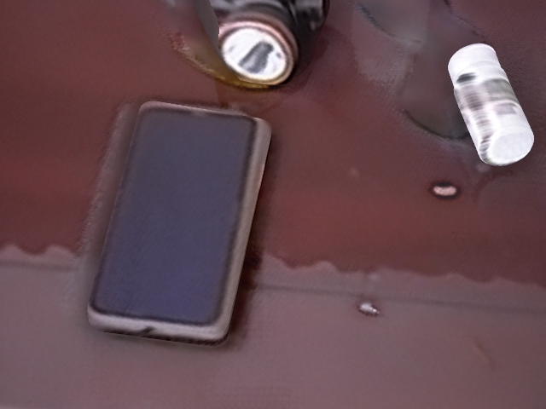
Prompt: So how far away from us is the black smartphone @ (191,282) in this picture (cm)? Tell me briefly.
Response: The black smartphone @ (191,282) is at a depth of 70.3 centimeters.

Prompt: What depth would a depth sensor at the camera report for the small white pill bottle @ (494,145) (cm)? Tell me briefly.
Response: Looking through the camera, the small white pill bottle @ (494,145) is about 74.1 centimeters away.

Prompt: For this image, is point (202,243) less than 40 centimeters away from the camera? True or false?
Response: False

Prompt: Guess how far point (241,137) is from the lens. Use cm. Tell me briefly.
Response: Seen from the camera, point (241,137) lies at a depth of 76.3 centimeters.

